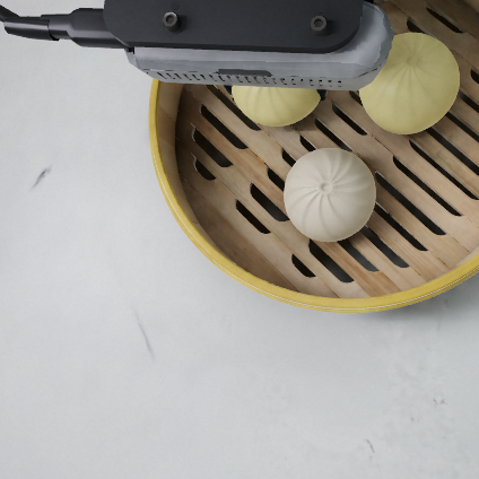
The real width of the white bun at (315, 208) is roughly 2.0 inches.
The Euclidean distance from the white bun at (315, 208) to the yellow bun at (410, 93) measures 3.1 inches.
